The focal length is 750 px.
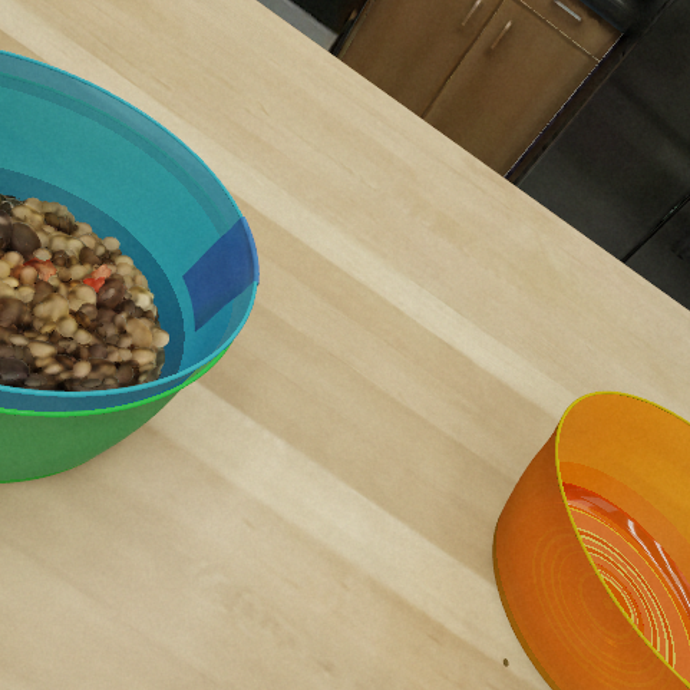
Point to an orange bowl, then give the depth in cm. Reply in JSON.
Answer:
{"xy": [634, 507], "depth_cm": 30.0}

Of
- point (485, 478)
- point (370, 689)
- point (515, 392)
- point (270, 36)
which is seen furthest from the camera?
point (270, 36)

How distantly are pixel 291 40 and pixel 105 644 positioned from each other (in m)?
0.388

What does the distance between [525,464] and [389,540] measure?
87 mm

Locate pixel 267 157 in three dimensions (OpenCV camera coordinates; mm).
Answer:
(-37, -89, 356)

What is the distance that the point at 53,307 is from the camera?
0.188 metres

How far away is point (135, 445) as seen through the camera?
21.2 centimetres

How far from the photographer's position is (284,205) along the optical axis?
1.101 ft

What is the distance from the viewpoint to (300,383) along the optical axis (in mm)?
265

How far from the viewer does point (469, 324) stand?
0.349 metres

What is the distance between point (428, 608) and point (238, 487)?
6.9 cm

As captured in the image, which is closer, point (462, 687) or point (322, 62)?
point (462, 687)

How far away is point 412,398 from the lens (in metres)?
0.292

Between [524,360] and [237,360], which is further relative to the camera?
[524,360]

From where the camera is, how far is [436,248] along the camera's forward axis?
381 mm

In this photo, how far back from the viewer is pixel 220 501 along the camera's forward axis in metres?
0.215

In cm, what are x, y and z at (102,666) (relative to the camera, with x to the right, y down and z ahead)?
(-5.6, 7.4, 16.8)

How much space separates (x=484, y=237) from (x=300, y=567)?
254 millimetres
